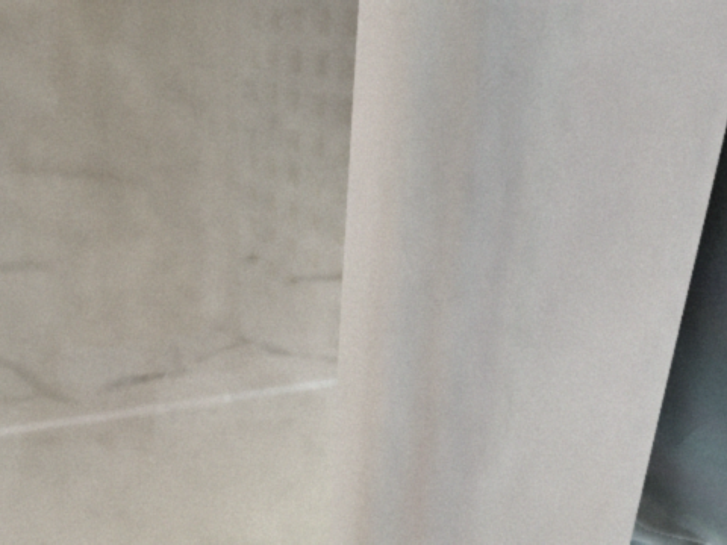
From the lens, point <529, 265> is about 2.2 centimetres away.
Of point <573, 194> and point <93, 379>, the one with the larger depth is point <93, 379>.
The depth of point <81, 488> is 13.7 centimetres.
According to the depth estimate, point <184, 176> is 12.2 centimetres from the camera.
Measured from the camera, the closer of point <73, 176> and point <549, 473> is point <549, 473>.
